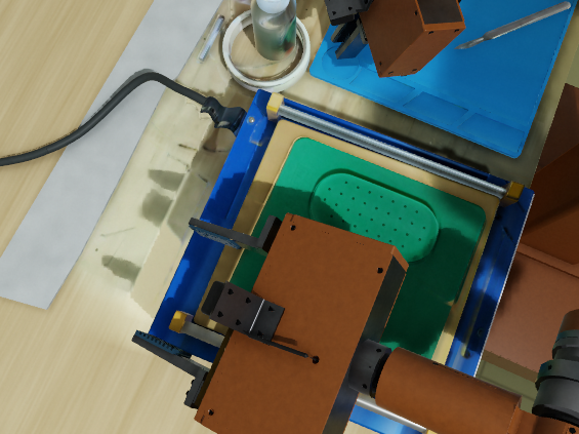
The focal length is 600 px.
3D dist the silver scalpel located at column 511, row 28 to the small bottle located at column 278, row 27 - 28.5 cm
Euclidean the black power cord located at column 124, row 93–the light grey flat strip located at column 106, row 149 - 6.6 cm
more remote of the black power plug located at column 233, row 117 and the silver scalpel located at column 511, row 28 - the silver scalpel
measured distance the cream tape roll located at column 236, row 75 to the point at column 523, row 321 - 74.3 cm
